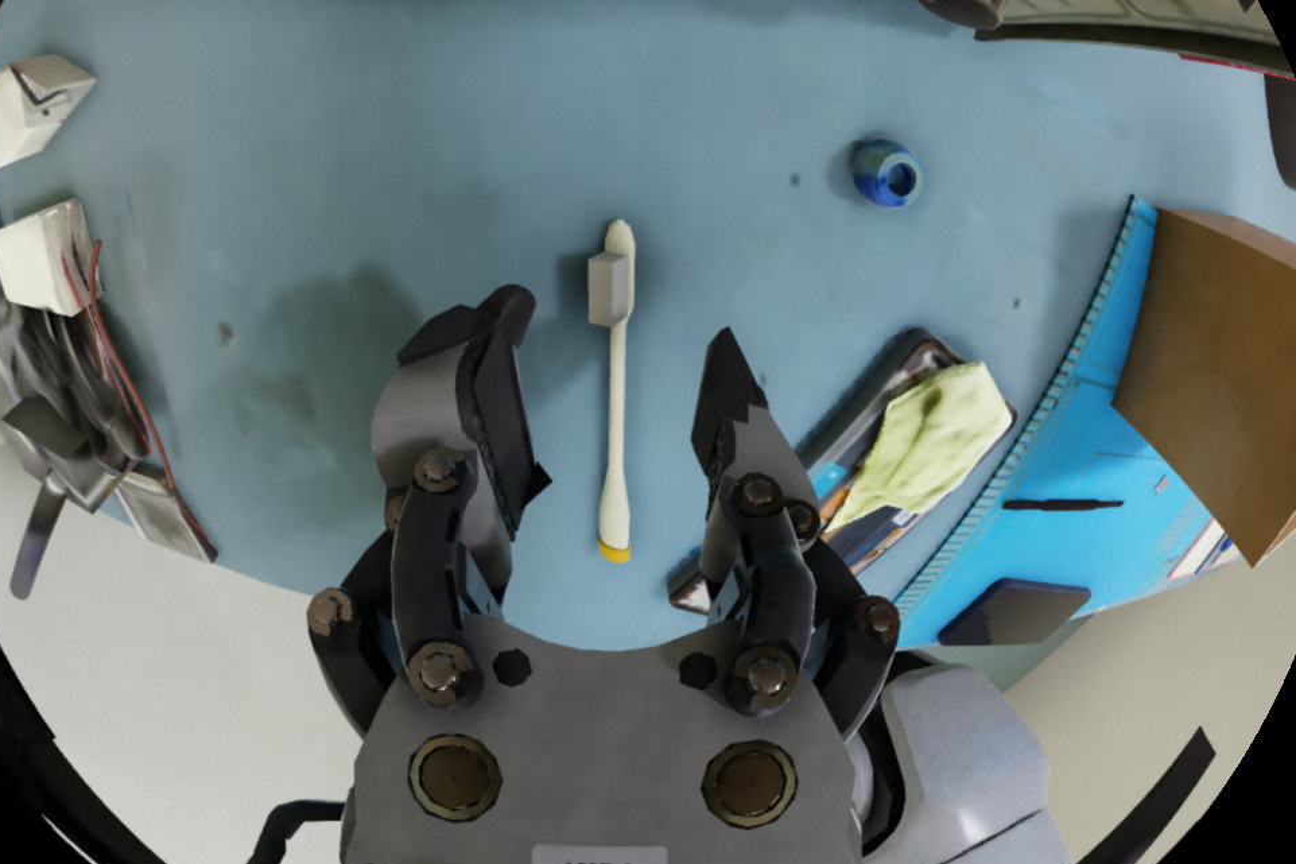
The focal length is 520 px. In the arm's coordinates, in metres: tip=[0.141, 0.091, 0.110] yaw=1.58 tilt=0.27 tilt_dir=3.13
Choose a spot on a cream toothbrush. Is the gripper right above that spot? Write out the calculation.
Cream toothbrush: at (620, 276)
Going straight down, the gripper lands at: (618, 314)
Error right in the image ≈ 0.001 m
Error up in the image ≈ 0.012 m
Image right, in the arm's axes = (cos(yaw), sin(yaw)) = (cos(1.58), sin(1.58)) = (-0.009, 1.000)
Image up, in the arm's axes = (-sin(yaw), cos(yaw)) = (-1.000, -0.009)
Move = error right × image right + error up × image up = 0.001 × (-0.009, 1.000) + 0.012 × (-1.000, -0.009) = (-0.012, 0.001) m
Goal = tip + move = (0.141, 0.091) + (-0.012, 0.001) = (0.129, 0.092) m
Distance to move = √((-0.012)² + 0.001²) = 0.012 m
Lined up (within 0.02 m)? 0.012 < 0.02, so yes
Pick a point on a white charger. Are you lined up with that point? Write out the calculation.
White charger: at (43, 271)
Going straight down, the gripper lands at: (618, 314)
Error right in the image ≈ -0.256 m
Error up in the image ≈ 0.038 m
Image right, in the arm's axes = (cos(yaw), sin(yaw)) = (cos(1.58), sin(1.58)) = (-0.009, 1.000)
Image up, in the arm's axes = (-sin(yaw), cos(yaw)) = (-1.000, -0.009)
Move = error right × image right + error up × image up = -0.256 × (-0.009, 1.000) + 0.038 × (-1.000, -0.009) = (-0.036, -0.256) m
Goal = tip + move = (0.141, 0.091) + (-0.036, -0.256) = (0.105, -0.165) m
Distance to move = √((-0.036)² + (-0.256)²) = 0.259 m
Lined up (within 0.02 m)? 0.259 ≥ 0.02, so no
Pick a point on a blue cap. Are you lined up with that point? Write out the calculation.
Blue cap: at (896, 179)
Going straight down, the gripper lands at: (618, 314)
Error right in the image ≈ 0.085 m
Error up in the image ≈ 0.045 m
Image right, in the arm's axes = (cos(yaw), sin(yaw)) = (cos(1.58), sin(1.58)) = (-0.009, 1.000)
Image up, in the arm's axes = (-sin(yaw), cos(yaw)) = (-1.000, -0.009)
Move = error right × image right + error up × image up = 0.085 × (-0.009, 1.000) + 0.045 × (-1.000, -0.009) = (-0.046, 0.085) m
Goal = tip + move = (0.141, 0.091) + (-0.046, 0.085) = (0.095, 0.176) m
Distance to move = √((-0.046)² + 0.085²) = 0.097 m
Lined up (within 0.02 m)? 0.097 ≥ 0.02, so no
